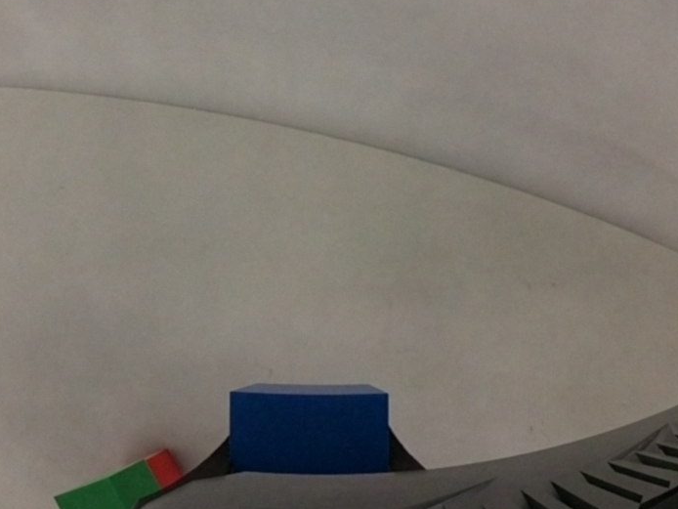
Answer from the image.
**Camera distance of the point at <162, 99>?
A. 22.5 centimeters B. 32.5 centimeters**
B

**Camera distance of the point at <308, 504>? Use cm.**
2.2 centimeters.

**Camera distance of the point at <646, 365>?
A. 8.0 centimeters B. 29.0 centimeters C. 55.2 centimeters D. 15.3 centimeters**
B

**Camera distance of the point at <632, 131>?
A. 20.8 centimeters B. 44.1 centimeters**
A

**Camera distance of the point at <343, 152>?
A. 15.2 centimeters B. 7.0 centimeters C. 71.0 centimeters D. 32.8 centimeters**
D

**Camera distance of the point at <265, 174>?
A. 31.7 centimeters B. 16.3 centimeters C. 120.5 centimeters D. 61.8 centimeters**
A

**Tell me the distance from the camera to the point at <209, 225>.
A. 50.8 centimeters B. 85.7 centimeters C. 144.8 centimeters D. 30.1 centimeters**
D

